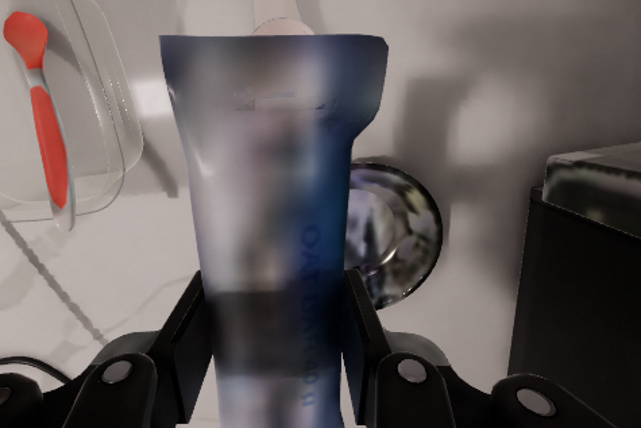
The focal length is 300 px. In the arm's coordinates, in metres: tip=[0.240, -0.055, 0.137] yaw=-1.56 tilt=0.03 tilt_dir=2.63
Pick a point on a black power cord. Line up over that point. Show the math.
Black power cord: at (42, 367)
Where the gripper would land: (292, 175)
Gap right in the image: about -0.269 m
Gap up in the image: about -0.210 m
Image right, in the arm's axes = (cos(yaw), sin(yaw)) = (cos(-1.56), sin(-1.56)) = (0.011, -1.000)
Image up, in the arm's axes = (-sin(yaw), cos(yaw)) = (1.000, 0.011)
Move = gap right * image right + gap up * image up = -0.269 * (0.011, -1.000) + (-0.210) * (1.000, 0.011) = (-0.213, 0.267) m
Target = tip + move = (0.240, -0.055) + (-0.213, 0.267) = (0.027, 0.212) m
Length of the move = sqrt((-0.213)^2 + 0.267^2) = 0.342 m
Lined up before moving (within 0.02 m)? 0.342 >= 0.02, so no
